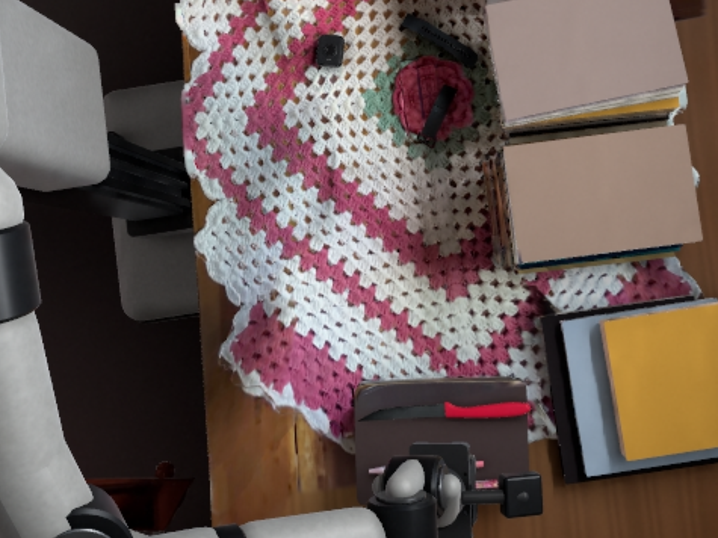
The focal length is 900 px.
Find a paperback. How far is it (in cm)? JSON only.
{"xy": [615, 29], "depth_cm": 104.4}
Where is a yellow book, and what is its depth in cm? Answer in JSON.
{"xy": [664, 367], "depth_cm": 109.7}
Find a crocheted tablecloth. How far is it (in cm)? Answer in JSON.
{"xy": [309, 349], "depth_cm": 118.6}
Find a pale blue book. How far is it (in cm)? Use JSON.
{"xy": [596, 422], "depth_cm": 112.7}
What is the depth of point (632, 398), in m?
1.095
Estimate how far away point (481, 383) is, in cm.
111.0
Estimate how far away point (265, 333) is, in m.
1.192
